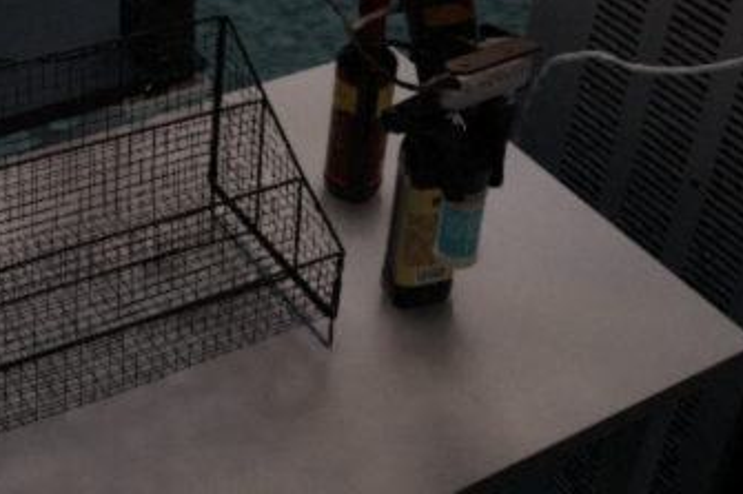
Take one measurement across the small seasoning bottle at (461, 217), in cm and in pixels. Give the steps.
Physical size ≈ 10.5 cm
Opposite edges: (453, 267), (474, 150)
Size in pixels = √((474 - 453)² + (267 - 150)²) = 119 px
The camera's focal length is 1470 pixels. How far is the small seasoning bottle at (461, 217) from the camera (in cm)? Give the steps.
Depth = focal length × physical size / size in pixels = 1470 × 10.5 / 119 = 129.7 cm
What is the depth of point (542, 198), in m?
1.572
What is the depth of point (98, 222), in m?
1.495
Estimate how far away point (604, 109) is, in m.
1.754
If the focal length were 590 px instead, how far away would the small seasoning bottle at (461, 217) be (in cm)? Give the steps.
Depth = focal length × physical size / size in pixels = 590 × 10.5 / 119 = 52.1 cm
